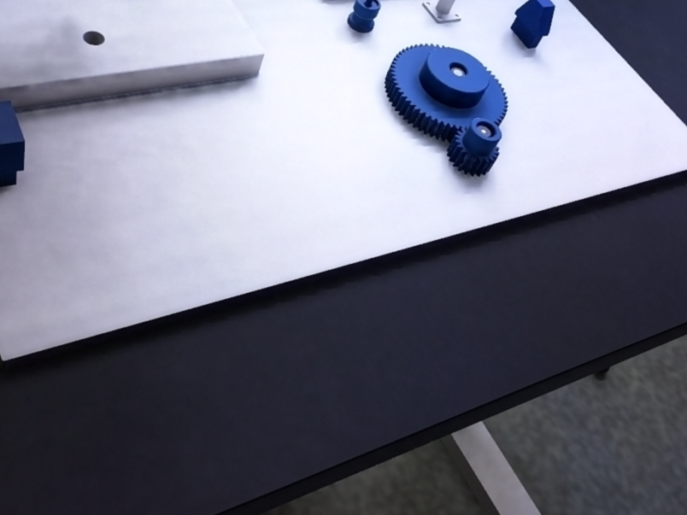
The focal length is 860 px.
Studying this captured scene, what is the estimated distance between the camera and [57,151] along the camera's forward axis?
34.2 cm

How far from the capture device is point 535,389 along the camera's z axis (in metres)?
0.366

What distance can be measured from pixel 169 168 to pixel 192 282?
5.7 centimetres

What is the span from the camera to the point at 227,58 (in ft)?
1.269

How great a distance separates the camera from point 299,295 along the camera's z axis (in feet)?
1.132

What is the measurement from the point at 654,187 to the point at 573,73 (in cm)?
8.0

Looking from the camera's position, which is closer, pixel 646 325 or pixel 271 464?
pixel 271 464

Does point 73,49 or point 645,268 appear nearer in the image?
point 73,49

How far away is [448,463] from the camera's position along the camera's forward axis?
1.332m

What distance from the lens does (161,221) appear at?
337 mm

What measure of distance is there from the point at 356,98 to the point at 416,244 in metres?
0.089

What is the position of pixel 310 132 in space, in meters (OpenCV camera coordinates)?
(-0.015, -0.057, 0.394)

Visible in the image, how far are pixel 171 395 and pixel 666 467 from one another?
1.331m

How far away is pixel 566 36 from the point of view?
510 mm

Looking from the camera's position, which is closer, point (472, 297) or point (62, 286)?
point (62, 286)

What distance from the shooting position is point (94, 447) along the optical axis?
282 millimetres

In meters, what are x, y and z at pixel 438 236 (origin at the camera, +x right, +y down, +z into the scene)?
(0.041, -0.009, 0.379)
